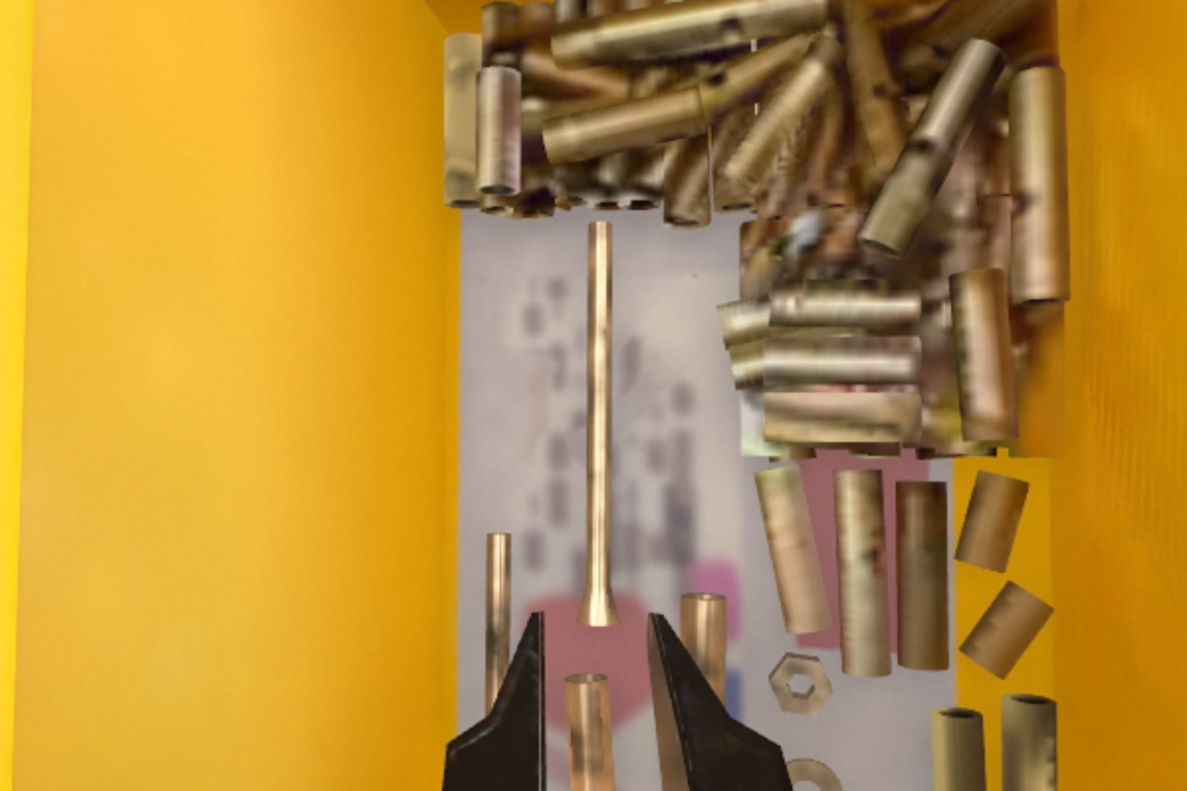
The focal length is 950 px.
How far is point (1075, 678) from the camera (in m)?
0.16
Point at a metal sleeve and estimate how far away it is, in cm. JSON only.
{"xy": [1019, 776], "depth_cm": 15.9}
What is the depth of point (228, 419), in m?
0.12
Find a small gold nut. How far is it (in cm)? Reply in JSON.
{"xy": [815, 673], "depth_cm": 16.9}
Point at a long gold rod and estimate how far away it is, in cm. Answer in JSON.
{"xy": [599, 558], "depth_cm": 17.7}
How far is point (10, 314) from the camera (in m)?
0.09
